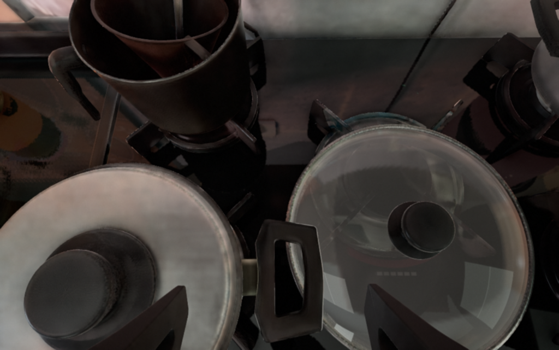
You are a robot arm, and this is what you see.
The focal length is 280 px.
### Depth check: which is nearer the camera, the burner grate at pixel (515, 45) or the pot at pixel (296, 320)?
pot

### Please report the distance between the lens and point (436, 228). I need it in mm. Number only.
223

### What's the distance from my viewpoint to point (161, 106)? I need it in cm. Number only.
26.2

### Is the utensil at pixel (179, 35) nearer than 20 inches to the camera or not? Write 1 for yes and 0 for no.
1

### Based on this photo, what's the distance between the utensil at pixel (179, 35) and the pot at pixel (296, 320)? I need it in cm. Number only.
29.3

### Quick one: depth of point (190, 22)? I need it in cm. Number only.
30.3

